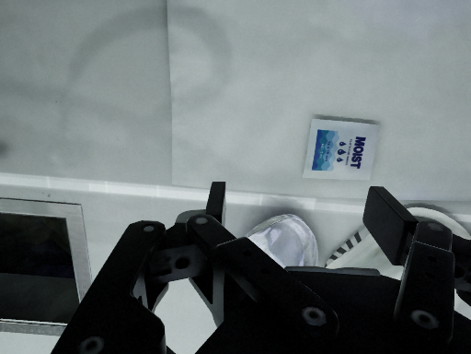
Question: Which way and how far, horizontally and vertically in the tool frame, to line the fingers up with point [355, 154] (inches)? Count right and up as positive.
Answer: (2.8, -0.4)

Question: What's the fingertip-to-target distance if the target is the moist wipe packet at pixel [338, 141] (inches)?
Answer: 4.5

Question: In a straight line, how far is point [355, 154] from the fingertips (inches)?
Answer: 4.8

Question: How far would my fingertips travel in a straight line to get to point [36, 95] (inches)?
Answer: 9.0

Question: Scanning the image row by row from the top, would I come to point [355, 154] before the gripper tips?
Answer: yes

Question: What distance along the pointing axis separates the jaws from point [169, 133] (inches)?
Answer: 4.3

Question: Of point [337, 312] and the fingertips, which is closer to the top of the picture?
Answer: the fingertips

